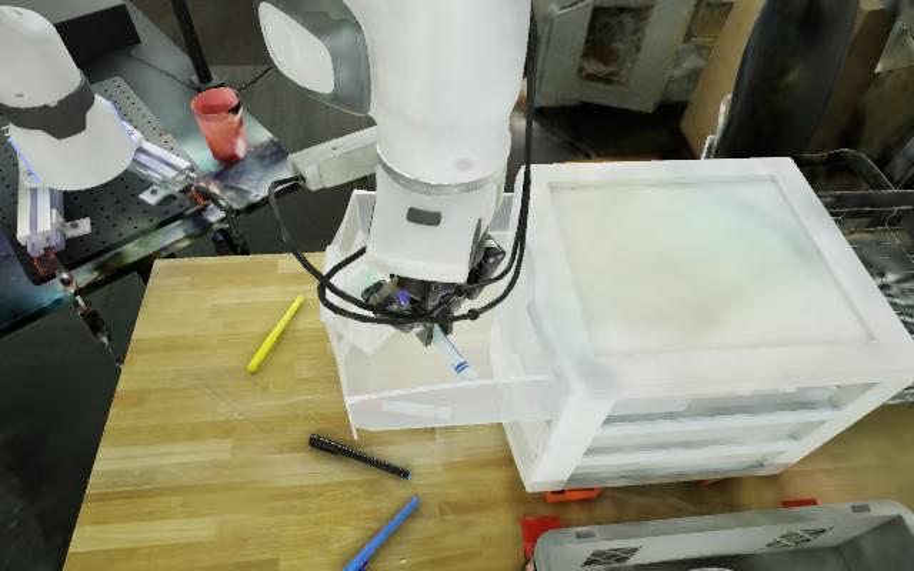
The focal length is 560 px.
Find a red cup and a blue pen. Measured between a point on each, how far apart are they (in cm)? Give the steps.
Red cup: pixel (223, 117), depth ≈ 95.0 cm
Blue pen: pixel (399, 520), depth ≈ 65.5 cm
Difference in the image plane ≈ 65.0 cm
Depth difference = 95.0 - 65.5 = 29.5 cm
Total distance = √(difference in the image plane² + depth difference²) = √(65.0² + 29.5²) = 71.4 cm
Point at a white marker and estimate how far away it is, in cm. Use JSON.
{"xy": [466, 369], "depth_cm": 50.9}
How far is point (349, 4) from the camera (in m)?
0.297
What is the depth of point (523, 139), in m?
2.313
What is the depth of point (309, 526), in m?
0.656
